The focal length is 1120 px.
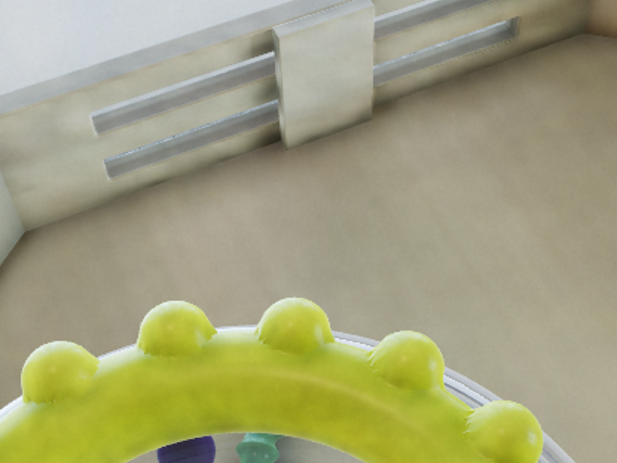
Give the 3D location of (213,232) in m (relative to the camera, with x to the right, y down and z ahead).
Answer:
(-0.029, 0.000, 0.343)

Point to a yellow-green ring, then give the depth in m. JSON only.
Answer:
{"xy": [158, 396], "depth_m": 0.106}

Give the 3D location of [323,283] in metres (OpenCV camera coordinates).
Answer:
(0.004, 0.015, 0.331)

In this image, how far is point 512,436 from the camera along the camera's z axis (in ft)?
0.33

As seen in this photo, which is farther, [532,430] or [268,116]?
[268,116]

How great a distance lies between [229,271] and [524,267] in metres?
0.09

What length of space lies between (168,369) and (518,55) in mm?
299

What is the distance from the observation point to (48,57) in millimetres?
397

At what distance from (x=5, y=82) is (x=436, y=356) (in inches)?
12.32

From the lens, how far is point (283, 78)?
1.102 feet

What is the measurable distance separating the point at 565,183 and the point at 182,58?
0.12 metres

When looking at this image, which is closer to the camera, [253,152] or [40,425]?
[40,425]

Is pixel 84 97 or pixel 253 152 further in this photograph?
pixel 253 152

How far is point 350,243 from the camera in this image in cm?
33.9

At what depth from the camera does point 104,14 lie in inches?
16.11

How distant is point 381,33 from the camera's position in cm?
35.0

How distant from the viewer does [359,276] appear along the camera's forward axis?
0.33 meters

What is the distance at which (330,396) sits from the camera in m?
0.11
